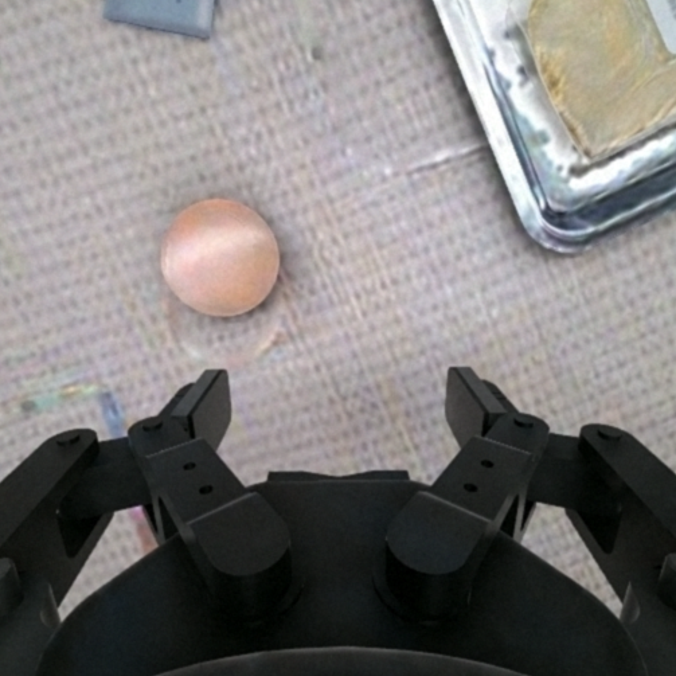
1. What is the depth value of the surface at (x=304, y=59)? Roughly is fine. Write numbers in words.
twenty-three centimetres
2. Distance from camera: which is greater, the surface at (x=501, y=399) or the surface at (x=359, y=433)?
the surface at (x=359, y=433)
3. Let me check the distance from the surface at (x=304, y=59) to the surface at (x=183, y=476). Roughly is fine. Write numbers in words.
twenty-four centimetres
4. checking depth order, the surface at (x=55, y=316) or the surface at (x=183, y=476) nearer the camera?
the surface at (x=183, y=476)
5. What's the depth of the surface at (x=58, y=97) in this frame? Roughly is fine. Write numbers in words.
twenty-three centimetres
